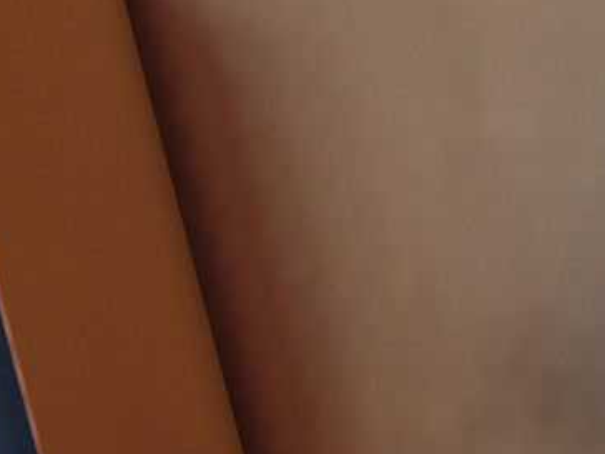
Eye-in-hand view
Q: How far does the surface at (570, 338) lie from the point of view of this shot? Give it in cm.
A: roughly 21.1 cm
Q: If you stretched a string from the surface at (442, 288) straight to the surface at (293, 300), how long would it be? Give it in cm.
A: roughly 2.5 cm
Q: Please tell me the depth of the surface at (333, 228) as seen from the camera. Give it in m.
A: roughly 0.222 m
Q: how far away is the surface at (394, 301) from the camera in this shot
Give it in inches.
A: roughly 8.7 in
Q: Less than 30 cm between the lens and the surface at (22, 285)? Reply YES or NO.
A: YES
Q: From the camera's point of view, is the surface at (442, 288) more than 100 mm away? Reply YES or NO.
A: YES
